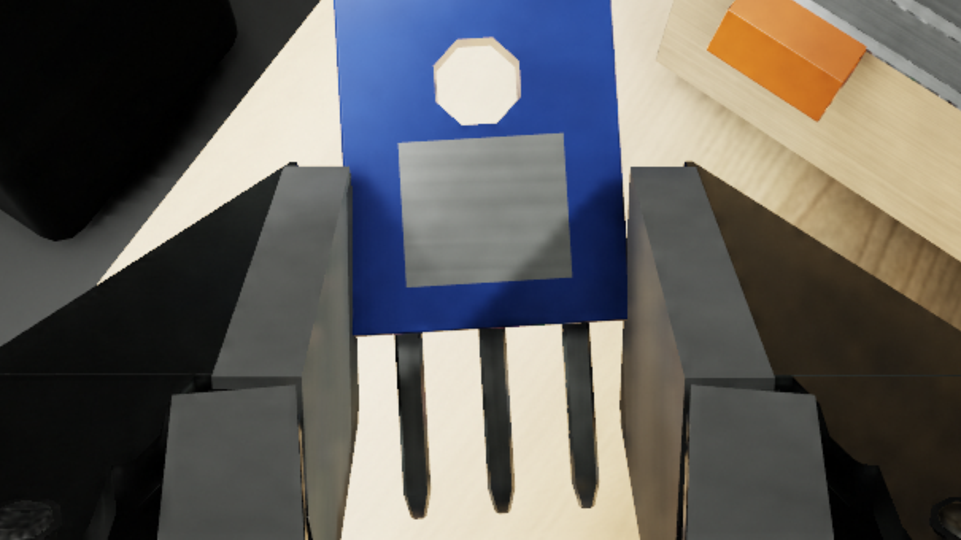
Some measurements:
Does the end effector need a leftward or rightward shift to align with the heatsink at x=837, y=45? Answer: right
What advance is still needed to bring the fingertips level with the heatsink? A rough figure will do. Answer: 12 centimetres
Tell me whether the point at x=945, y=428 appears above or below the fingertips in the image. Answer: below
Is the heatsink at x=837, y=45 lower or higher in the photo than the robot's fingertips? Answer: higher
